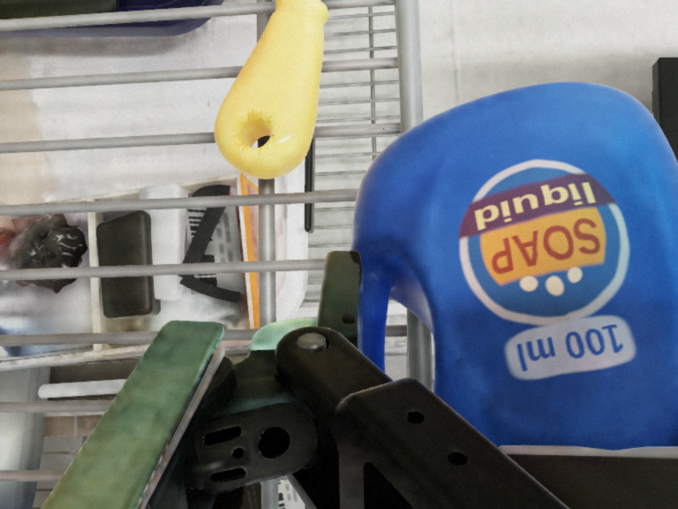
In terms of depth, which comes first from the camera: the toy knife at pixel (268, 94) or the point at (172, 83)?
(A) the point at (172, 83) (B) the toy knife at pixel (268, 94)
B
I'm wondering how far the point at (357, 494) is from the toy knife at pixel (268, 94).
(A) 11.4 inches (B) 5.3 inches
B
Find the depth of the point at (390, 464).
(A) 5.6 inches (B) 2.2 inches (C) 3.5 inches (D) 1.4 inches
C
Find the depth of the point at (357, 494).
(A) 1.8 inches (B) 0.8 inches (C) 8.7 inches (D) 4.0 inches
D
Distance, the point at (146, 114) to the point at (308, 46)?
(A) 19.5 inches (B) 6.4 inches (C) 11.2 inches
A
Does the point at (541, 275) appear closer to the camera than the point at (308, 46) in this picture?
(A) Yes (B) No
A
How far away from the viewer does the point at (609, 432) sit?
(A) 7.6 inches (B) 17.5 inches (C) 11.5 inches (D) 5.0 inches
D
Is the point at (146, 114) at less than 50 inches from the camera?
(A) Yes (B) No
A
